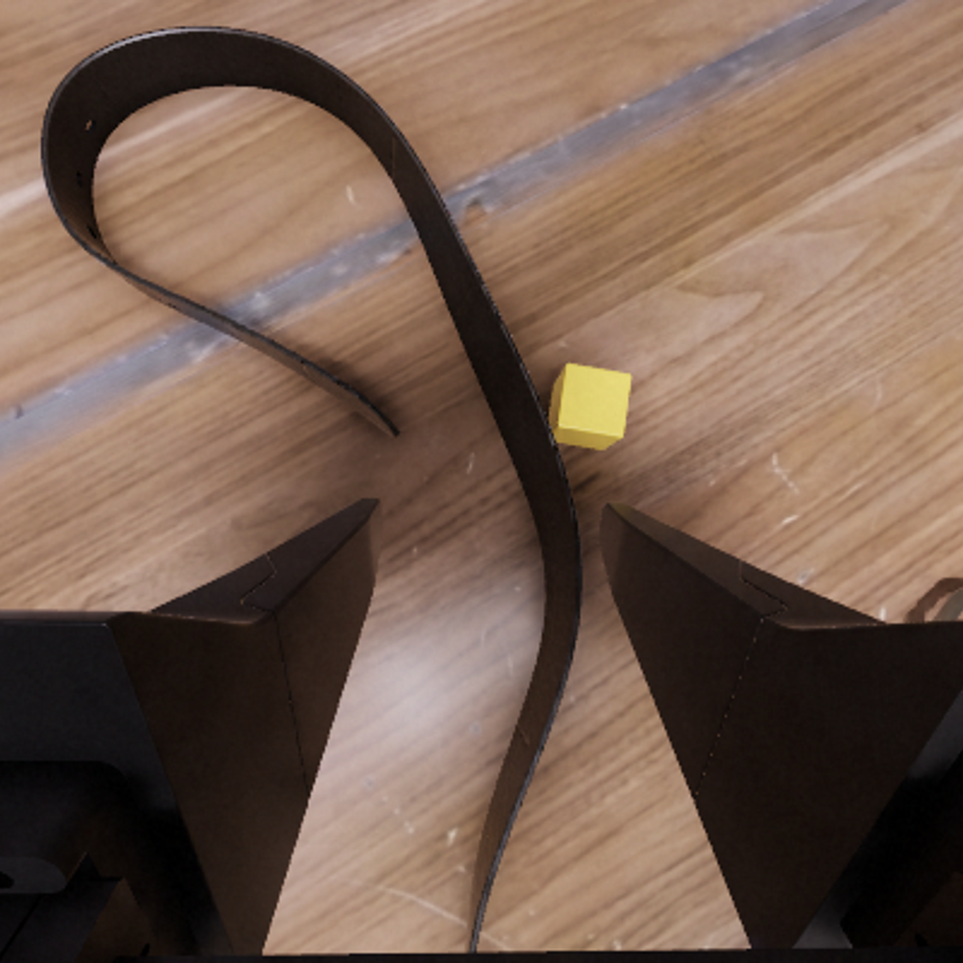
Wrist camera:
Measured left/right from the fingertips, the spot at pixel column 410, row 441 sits 3 cm to the left.
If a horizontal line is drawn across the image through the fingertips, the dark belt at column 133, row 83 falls above it.
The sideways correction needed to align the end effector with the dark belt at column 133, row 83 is 15 cm to the left.
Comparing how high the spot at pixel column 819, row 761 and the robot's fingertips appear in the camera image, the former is lower.
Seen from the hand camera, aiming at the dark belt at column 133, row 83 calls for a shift up.
